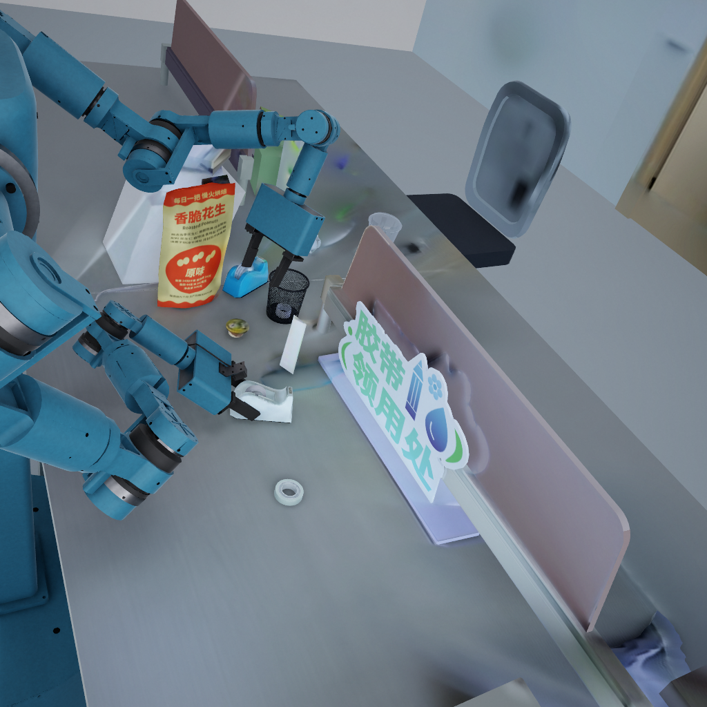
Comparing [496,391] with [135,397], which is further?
[496,391]

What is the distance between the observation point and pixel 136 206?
1.686 metres

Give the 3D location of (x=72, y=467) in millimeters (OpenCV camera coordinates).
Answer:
(-327, 133, 834)

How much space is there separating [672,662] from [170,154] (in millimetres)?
1192

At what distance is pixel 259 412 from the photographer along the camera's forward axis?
4.365 feet

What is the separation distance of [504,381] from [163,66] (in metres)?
1.979

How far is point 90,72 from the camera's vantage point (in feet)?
3.992

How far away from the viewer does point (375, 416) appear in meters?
1.407

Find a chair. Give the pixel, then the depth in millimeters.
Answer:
(503, 171), 2914 millimeters

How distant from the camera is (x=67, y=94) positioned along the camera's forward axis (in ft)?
3.925

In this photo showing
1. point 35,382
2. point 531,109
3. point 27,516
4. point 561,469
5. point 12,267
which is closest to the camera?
point 12,267

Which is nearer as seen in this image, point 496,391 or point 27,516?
point 496,391

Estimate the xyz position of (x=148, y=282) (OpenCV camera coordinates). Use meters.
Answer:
(-0.460, -0.161, 1.606)

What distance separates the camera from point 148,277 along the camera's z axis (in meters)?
1.608

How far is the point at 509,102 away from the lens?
2824mm

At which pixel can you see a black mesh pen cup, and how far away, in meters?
[286,321], 1.612 meters

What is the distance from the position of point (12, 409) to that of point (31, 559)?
0.787m

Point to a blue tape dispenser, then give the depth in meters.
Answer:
(239,291), 1.631 meters

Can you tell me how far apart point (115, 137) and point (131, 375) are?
489mm

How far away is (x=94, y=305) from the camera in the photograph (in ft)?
2.279
